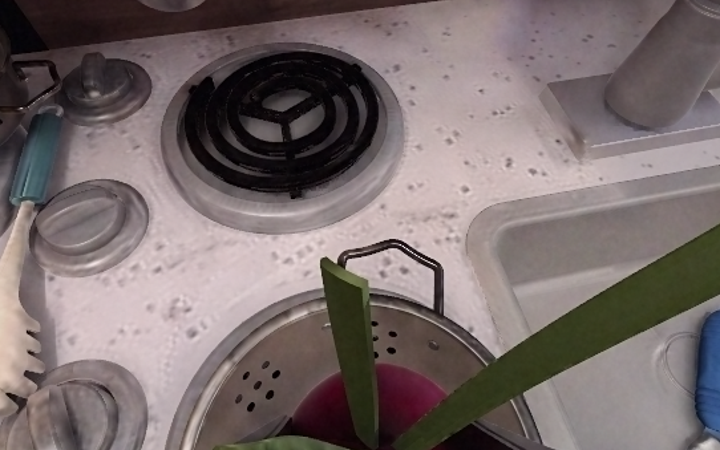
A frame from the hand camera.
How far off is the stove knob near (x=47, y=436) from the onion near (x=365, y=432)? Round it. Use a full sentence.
The segment joining the onion near (x=365, y=432) and the stove knob near (x=47, y=436) has a length of 0.13 m.
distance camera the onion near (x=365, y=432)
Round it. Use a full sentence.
The onion near (x=365, y=432) has a depth from the camera of 0.09 m.
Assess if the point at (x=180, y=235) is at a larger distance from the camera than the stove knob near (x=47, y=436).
Yes.
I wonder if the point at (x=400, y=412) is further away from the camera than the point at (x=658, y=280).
Yes.
